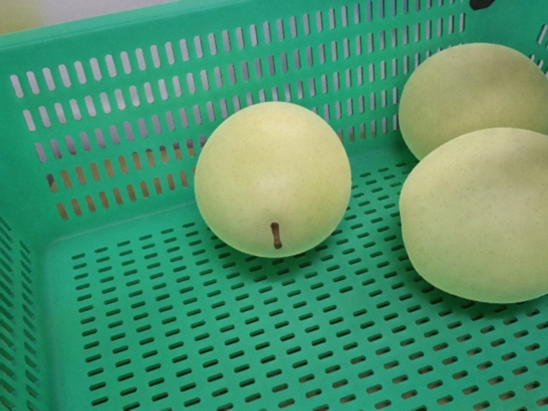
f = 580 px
Checking: how far is the spot at (x=526, y=351) from my camera right now? (in centimeters) A rough figure will do. -> Approx. 24 centimeters
For this image, determine the depth of the green plastic basket at (x=64, y=378). (in centimeters) A rough figure will do. -> Approx. 25 centimeters
Camera-to-spot at (x=294, y=404) range? (in centimeters) A rough figure will do. -> Approx. 23 centimeters
Report the depth value at the spot at (x=229, y=325). (in centimeters) A rough figure will do. -> Approx. 26 centimeters
The spot at (x=365, y=353): less than 60 centimeters from camera? Return a boolean. -> True
Find out if the spot at (x=459, y=7) is farther than 20 centimeters from the camera
Return a boolean. -> True
Report the depth value at the spot at (x=395, y=209). (in centimeters) A rough figure will do. -> Approx. 31 centimeters
From the camera, how far is the spot at (x=366, y=288)? (in centimeters) A rough figure will do. -> Approx. 27 centimeters
